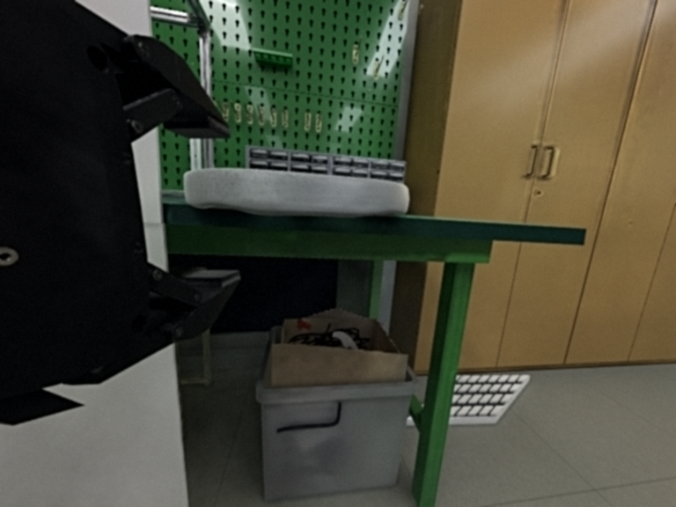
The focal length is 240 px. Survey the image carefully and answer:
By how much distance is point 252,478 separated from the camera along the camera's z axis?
0.752m

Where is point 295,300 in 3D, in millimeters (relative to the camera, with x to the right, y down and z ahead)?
(-236, 261, 1319)

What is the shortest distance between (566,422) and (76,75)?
1.640m

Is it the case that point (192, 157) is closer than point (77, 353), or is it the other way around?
point (77, 353)

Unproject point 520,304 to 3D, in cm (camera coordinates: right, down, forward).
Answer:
(97.5, 27.5, 127.2)

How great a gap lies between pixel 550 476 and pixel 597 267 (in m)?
1.090

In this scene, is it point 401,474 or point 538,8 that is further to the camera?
point 538,8

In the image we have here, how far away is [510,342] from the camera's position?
4.293ft

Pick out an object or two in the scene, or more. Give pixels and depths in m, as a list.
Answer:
- white grating (473, 393): 1.143 m
- gray storage tub (305, 441): 0.669 m
- gray spoked wheel (269, 201): 0.206 m

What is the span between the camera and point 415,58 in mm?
1264

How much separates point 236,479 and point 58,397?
99.0 cm

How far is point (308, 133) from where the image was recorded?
1091 millimetres

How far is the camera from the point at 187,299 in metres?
0.100

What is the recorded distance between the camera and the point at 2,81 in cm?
3.7

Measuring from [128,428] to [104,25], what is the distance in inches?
18.23

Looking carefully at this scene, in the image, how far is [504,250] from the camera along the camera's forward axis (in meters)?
1.196

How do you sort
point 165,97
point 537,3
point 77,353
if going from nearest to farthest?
point 77,353
point 165,97
point 537,3

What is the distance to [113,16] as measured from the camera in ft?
0.794
